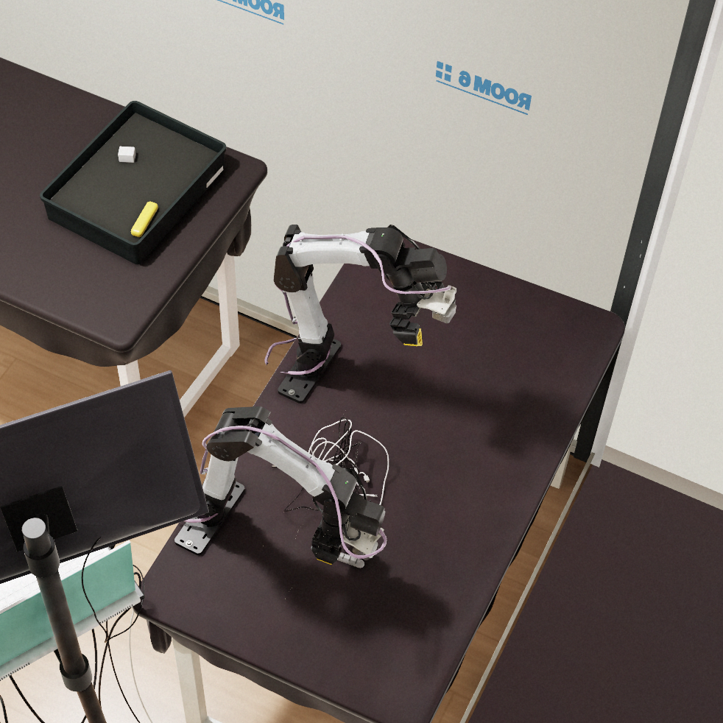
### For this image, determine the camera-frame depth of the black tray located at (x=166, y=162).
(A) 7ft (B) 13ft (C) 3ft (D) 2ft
B

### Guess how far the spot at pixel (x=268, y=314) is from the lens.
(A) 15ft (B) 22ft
A

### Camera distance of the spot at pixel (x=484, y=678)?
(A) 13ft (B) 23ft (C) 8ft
A

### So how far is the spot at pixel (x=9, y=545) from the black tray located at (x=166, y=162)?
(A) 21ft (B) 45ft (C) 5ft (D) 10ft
C

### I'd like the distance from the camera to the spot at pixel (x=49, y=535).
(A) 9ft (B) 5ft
A

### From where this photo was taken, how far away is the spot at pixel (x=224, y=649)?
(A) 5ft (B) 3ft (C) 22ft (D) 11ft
D

